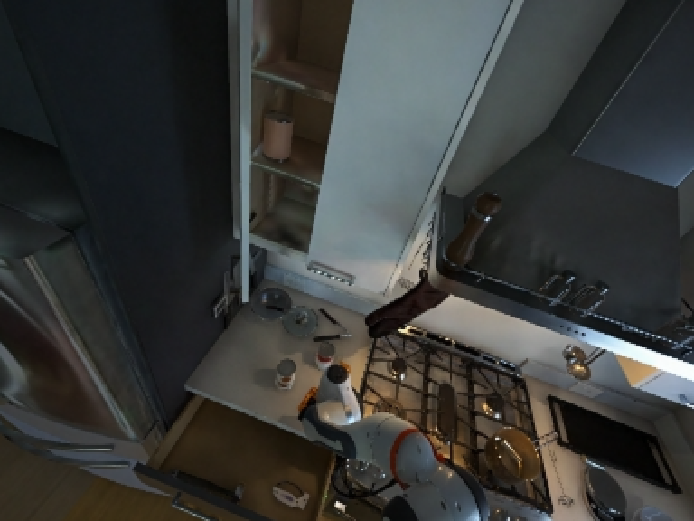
Taking depth into account, the dark brown oven mitt at (418, 299) and the drawer at (215, 427) are 1001 mm apart.
A string stretched from the black tray at (582, 431) to pixel (84, 254) would measure 1967 mm.
From the lens, the dark brown oven mitt at (418, 299) is about 1048 mm away.
The camera sees pixel (84, 254) at a depth of 622 mm.
Measured in 3D, the distance from pixel (396, 237) to pixel (35, 480) is 2186 mm.
Of the drawer at (215, 427) and pixel (396, 237), the lower depth value goes to pixel (396, 237).
Of pixel (4, 44) and pixel (253, 424), the more remote from the camera is pixel (253, 424).
From where the picture was taken, the black tray at (582, 431) is about 1424 mm away.
